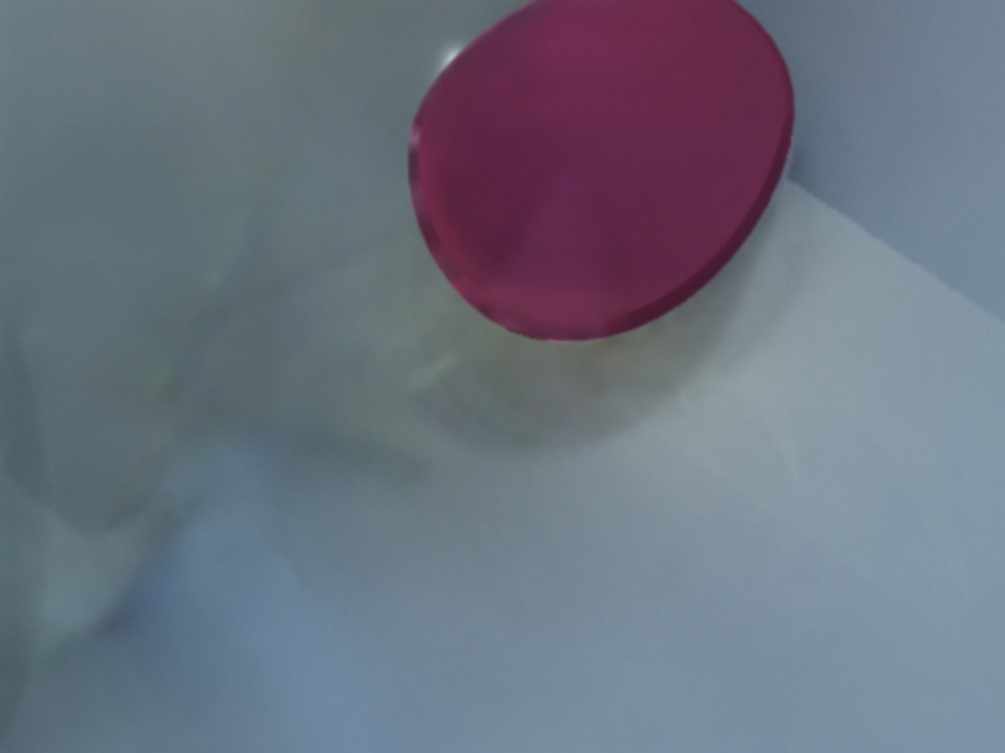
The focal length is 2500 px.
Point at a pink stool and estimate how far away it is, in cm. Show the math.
Location: (649, 157)
Edges: (448, 280), (758, 21)
Span in the image = √((758 − 448)² + (280 − 21)²) = 404 px
Physical span ≈ 23.8 cm
Distance = focal length × physical span / span in the image = 2500 × 23.8 / 404 = 147.3 cm
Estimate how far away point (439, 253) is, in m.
1.359
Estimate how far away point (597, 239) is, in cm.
136.6
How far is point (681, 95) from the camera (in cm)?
140.7
